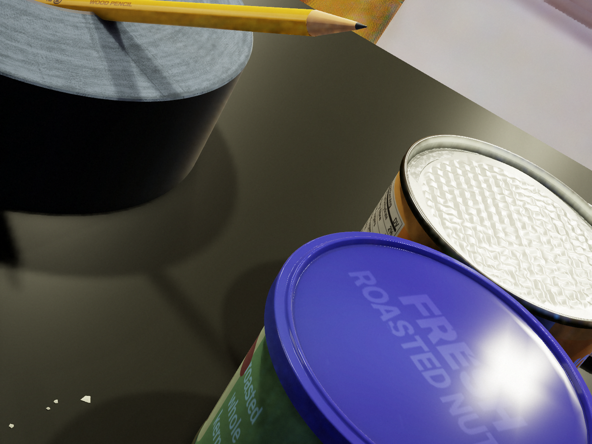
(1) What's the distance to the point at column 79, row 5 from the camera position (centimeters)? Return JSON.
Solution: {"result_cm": 34.0}
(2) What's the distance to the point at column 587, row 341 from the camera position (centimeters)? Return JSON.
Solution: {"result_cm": 31.5}
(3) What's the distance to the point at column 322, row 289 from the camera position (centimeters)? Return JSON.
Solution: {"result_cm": 25.7}
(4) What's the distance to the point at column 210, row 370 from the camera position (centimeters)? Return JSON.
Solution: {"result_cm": 31.4}
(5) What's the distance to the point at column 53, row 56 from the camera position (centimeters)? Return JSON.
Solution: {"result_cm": 31.2}
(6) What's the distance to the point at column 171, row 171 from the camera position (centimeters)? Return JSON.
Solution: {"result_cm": 35.8}
